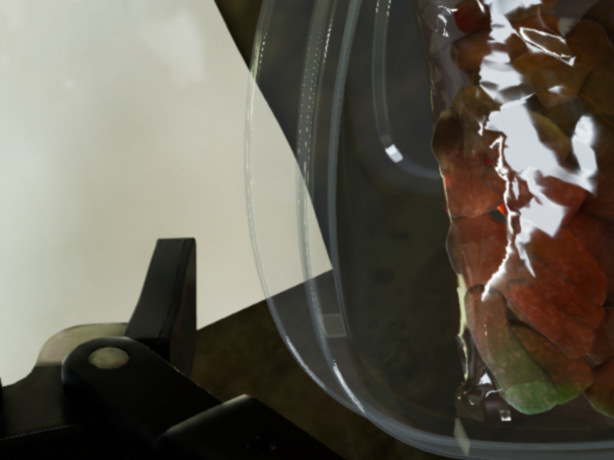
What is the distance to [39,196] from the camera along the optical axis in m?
0.250

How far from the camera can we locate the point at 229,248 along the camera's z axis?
26.7 centimetres

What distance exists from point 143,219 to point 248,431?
172 millimetres

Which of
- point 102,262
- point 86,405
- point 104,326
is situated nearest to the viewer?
point 86,405

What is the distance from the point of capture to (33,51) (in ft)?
0.761

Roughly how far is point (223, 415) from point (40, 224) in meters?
0.174

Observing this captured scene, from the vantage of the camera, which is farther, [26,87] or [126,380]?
[26,87]

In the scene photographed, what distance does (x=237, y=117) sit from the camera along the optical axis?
0.819 feet

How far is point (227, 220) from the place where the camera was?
0.862 ft

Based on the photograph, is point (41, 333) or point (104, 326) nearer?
point (104, 326)

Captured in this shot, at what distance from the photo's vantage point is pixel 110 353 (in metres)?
0.114

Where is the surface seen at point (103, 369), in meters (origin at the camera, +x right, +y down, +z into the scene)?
(-0.025, 0.017, 0.110)

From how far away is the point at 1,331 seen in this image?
26.8cm

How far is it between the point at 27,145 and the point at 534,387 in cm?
14.6

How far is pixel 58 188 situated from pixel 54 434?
15.2 cm

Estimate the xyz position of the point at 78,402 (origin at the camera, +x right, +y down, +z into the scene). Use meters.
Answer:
(-0.028, 0.021, 0.109)

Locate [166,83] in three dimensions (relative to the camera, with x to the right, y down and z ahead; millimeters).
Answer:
(-39, -40, 242)

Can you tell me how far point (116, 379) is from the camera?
108 millimetres

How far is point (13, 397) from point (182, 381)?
0.023 meters

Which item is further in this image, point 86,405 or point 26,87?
point 26,87

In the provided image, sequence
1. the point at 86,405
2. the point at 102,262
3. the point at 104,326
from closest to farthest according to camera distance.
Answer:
the point at 86,405 < the point at 104,326 < the point at 102,262

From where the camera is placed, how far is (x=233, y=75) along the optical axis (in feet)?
0.802
